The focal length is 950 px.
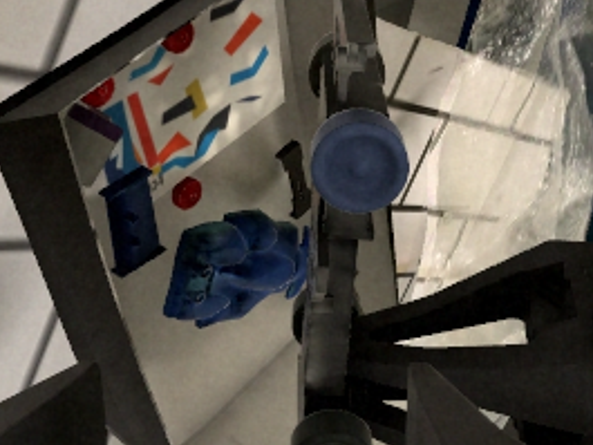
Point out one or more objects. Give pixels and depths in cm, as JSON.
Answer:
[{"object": "clear plastic sheet", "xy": [562, 133], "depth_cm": 67.2}, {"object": "small dark blue wheel", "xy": [356, 180], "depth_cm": 20.8}, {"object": "black toy car chassis", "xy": [318, 316], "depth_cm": 24.3}]

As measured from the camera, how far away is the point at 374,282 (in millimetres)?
487

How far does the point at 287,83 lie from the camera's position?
42.2 cm

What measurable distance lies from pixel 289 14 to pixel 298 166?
7.7cm

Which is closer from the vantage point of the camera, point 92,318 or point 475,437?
point 475,437

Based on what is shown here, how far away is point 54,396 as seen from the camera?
0.12 metres

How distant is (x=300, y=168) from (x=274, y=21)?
0.08 m

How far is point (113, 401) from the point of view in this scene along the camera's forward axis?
0.42 metres

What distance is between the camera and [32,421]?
0.11 meters

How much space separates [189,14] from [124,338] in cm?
12.1

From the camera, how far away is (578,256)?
0.27 m

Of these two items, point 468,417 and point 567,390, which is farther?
point 567,390

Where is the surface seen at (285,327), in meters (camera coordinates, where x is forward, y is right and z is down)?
(0.502, -0.006, 0.055)

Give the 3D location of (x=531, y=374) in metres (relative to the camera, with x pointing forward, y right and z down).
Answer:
(0.233, 0.058, 0.037)

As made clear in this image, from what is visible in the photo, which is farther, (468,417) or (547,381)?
(547,381)

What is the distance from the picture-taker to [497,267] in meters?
0.28

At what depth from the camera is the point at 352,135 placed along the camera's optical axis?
0.659ft

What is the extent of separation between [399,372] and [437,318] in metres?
0.03
